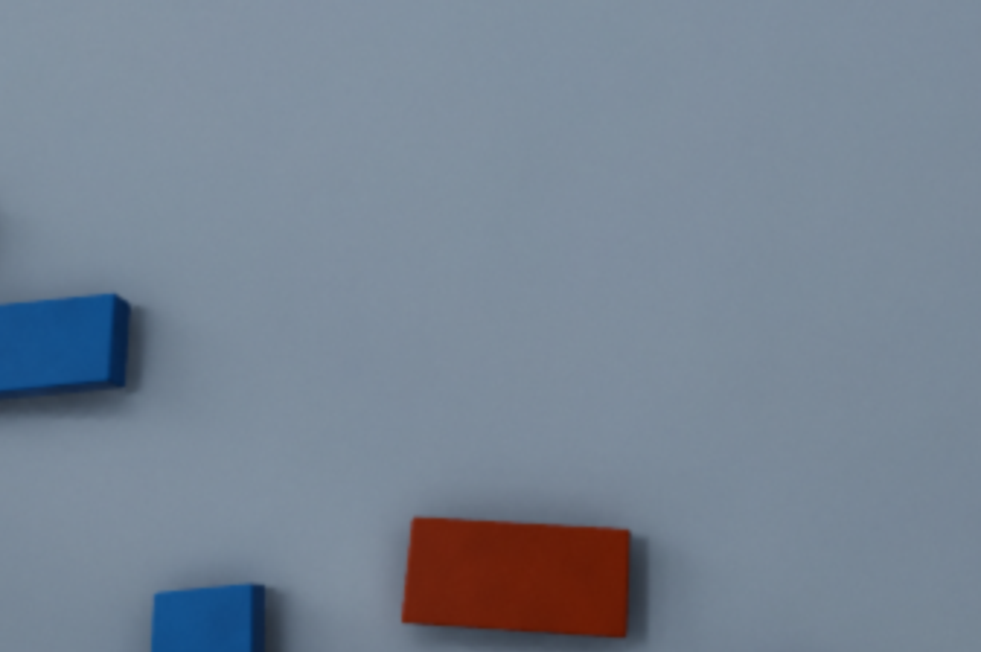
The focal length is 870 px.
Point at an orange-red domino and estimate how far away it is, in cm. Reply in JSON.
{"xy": [467, 563], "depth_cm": 17.3}
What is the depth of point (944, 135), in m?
0.203
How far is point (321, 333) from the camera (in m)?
0.197
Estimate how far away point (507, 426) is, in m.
0.188
